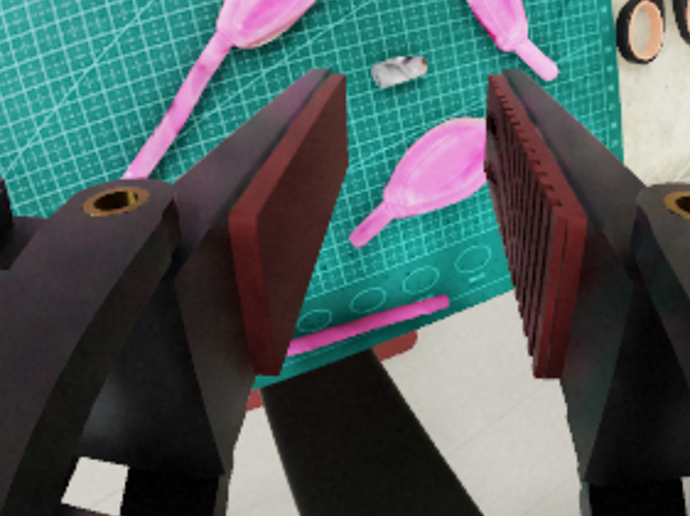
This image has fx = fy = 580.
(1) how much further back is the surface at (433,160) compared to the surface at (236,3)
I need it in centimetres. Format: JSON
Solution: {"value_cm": 5.3}
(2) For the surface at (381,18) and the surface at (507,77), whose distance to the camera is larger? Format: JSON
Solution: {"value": "surface at (381,18)"}
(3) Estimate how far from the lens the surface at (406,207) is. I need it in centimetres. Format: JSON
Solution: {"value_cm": 24.3}
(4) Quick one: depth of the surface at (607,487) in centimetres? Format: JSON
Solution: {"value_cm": 5.1}
